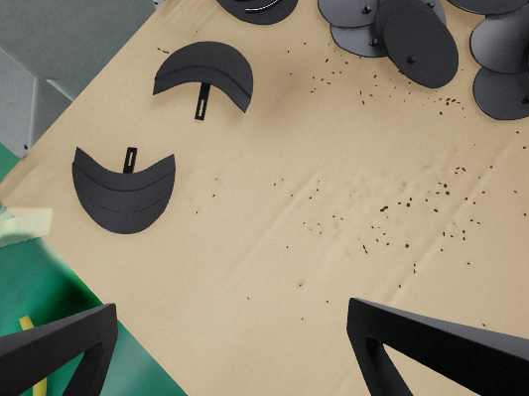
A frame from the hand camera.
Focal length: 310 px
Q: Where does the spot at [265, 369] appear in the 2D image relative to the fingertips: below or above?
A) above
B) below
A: B)
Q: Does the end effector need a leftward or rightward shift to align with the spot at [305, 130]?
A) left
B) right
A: B)
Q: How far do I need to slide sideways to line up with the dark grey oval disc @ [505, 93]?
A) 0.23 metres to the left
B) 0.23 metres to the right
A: B)
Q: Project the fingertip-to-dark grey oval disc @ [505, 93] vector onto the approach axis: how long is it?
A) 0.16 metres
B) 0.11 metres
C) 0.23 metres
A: A)
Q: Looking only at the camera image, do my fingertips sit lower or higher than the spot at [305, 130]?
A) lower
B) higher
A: A)
